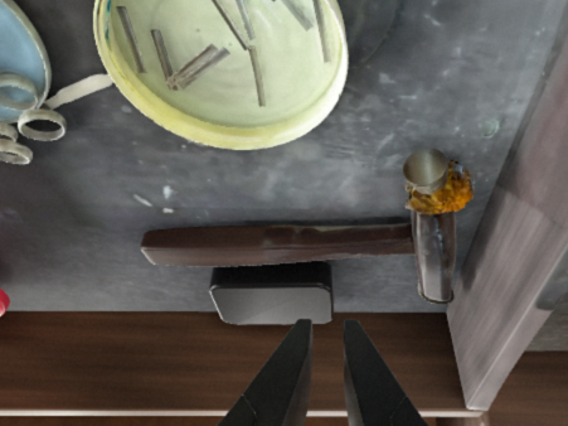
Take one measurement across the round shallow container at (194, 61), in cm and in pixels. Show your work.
Physical span ≈ 11.0 cm
Opposite edges: (102, 61), (347, 61)
Span in pixels = 347 - 102 = 245 px
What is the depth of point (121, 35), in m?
0.215
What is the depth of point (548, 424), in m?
0.424
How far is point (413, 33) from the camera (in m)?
0.217
